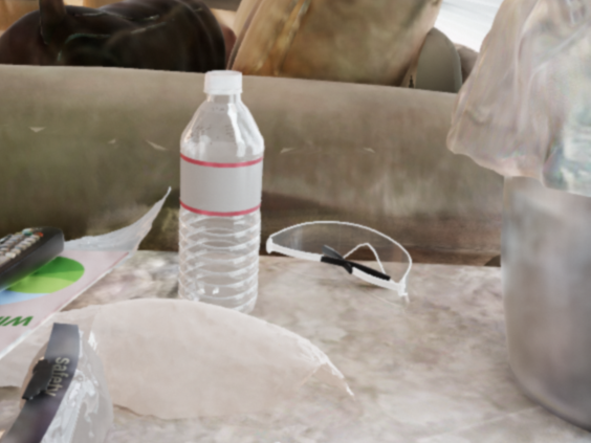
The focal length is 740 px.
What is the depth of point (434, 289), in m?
0.67
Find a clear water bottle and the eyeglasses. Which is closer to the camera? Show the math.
Clear water bottle: pixel (227, 197), depth ≈ 54.9 cm
Eyeglasses: pixel (297, 242), depth ≈ 71.4 cm
Comparison: 54.9 < 71.4
Closer to the camera: clear water bottle
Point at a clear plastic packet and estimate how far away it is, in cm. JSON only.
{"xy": [77, 411], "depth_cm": 40.8}
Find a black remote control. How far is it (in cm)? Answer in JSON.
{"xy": [18, 259], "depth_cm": 58.9}
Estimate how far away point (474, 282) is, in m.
0.69
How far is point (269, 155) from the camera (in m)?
0.71
